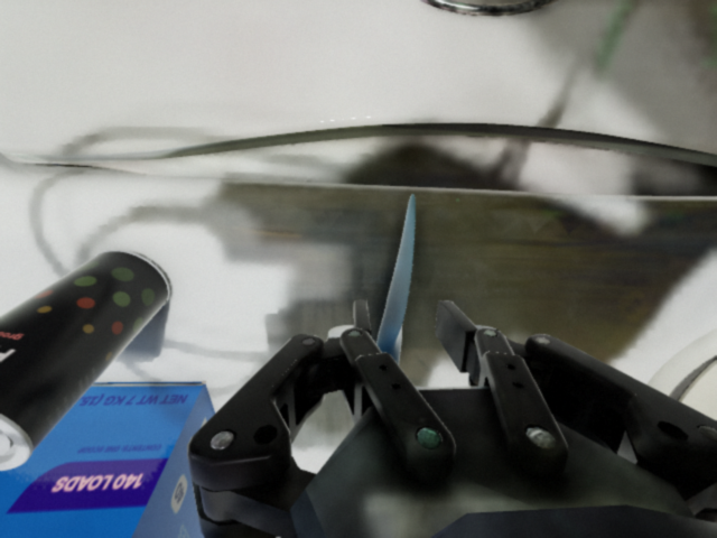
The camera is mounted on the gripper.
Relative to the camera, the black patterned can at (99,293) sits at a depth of 13 cm.
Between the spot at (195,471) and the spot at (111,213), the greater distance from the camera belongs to the spot at (111,213).
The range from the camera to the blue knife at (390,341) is 18 cm.
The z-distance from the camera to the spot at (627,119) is 16 cm.
